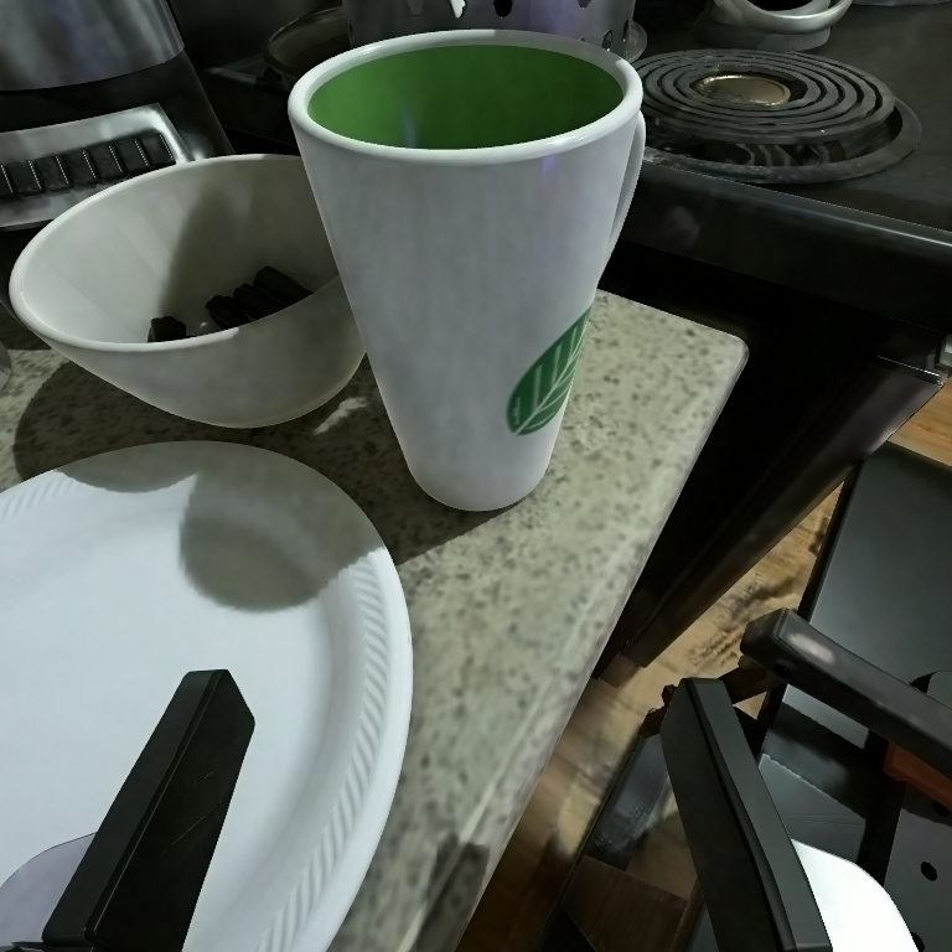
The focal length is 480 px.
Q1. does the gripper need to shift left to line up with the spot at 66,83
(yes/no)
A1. yes

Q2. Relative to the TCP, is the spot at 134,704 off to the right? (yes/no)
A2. no

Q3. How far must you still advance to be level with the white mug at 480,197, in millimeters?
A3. 50 mm

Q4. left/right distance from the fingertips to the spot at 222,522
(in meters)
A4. left: 0.109 m

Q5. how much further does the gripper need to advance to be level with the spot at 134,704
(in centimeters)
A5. 2.8 cm

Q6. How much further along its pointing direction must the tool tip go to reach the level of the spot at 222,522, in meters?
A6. 0.097 m

